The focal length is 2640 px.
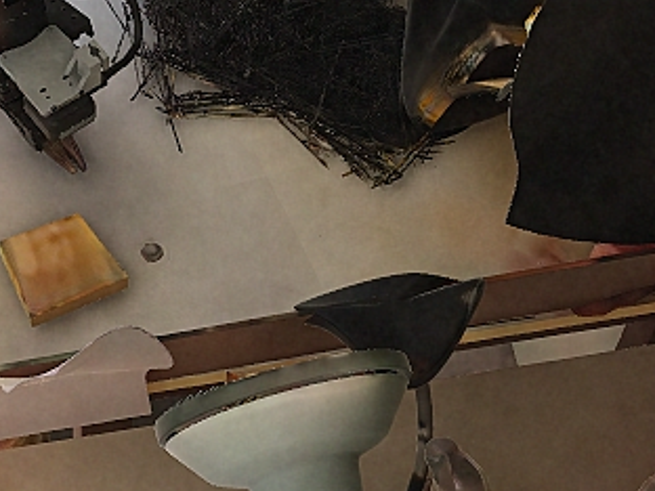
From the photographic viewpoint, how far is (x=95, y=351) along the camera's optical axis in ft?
5.836

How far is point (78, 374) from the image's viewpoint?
6.063 feet

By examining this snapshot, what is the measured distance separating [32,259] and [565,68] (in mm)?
488

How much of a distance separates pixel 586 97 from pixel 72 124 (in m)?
0.403

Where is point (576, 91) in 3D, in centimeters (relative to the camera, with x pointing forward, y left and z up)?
(173.0, -16.3, 10.1)

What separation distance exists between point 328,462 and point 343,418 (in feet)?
0.116

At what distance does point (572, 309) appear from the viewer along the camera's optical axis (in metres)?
2.020

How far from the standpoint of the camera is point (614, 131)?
179.3cm

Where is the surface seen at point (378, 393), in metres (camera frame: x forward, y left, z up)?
(1.634, -0.032, -0.092)

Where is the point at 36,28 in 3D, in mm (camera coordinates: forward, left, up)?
(1956, 216, 161)

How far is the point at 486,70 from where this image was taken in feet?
6.616

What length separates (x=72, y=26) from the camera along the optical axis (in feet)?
6.483

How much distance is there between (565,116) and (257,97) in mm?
388

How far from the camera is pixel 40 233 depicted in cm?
199.0

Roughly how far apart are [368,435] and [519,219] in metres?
0.272

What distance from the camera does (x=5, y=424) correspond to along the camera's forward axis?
1906 millimetres

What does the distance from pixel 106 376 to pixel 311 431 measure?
0.959 ft

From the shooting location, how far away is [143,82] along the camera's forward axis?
2.074 metres
